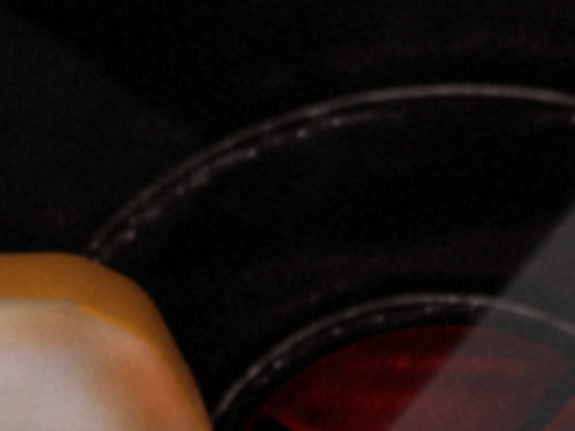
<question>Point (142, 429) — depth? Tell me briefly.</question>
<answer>Seen from the camera, point (142, 429) lies at a depth of 133mm.</answer>
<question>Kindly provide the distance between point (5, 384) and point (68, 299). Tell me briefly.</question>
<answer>The segment joining point (5, 384) and point (68, 299) has a length of 11mm.</answer>
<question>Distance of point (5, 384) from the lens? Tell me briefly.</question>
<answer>Seen from the camera, point (5, 384) lies at a depth of 130mm.</answer>
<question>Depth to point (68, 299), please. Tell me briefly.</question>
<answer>Point (68, 299) is at a depth of 131mm.</answer>
